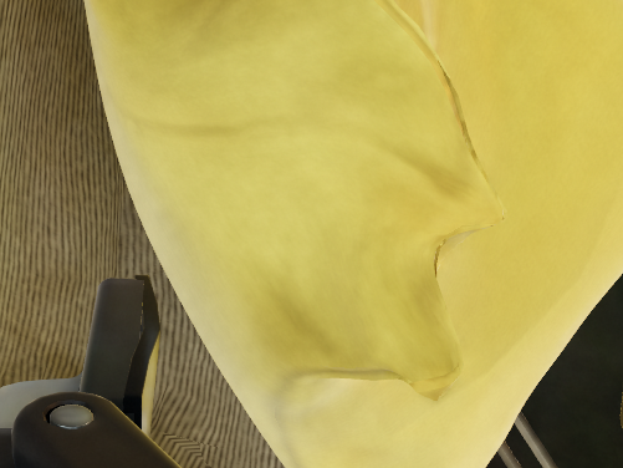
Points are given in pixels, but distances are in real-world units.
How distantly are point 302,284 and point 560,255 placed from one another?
0.148m

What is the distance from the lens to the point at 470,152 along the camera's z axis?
175 mm

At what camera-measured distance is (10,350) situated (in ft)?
1.177

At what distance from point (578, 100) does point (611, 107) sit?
1.6 cm

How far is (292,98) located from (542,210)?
0.412 ft

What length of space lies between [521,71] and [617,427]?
4.627ft

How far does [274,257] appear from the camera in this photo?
0.184 metres

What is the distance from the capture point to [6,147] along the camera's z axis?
0.358 metres

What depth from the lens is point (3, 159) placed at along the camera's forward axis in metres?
0.353

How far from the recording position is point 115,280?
6.17 inches

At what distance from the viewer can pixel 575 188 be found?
29.9 centimetres

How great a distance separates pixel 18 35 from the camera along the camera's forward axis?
14.60 inches

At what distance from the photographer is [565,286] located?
32.4cm

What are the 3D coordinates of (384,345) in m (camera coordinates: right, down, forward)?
(0.010, 0.015, 0.162)

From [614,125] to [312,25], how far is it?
0.136 m

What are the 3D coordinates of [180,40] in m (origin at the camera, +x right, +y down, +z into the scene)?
(-0.025, -0.037, 0.216)

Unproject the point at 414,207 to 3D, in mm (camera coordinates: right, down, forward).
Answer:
(15, -4, 168)
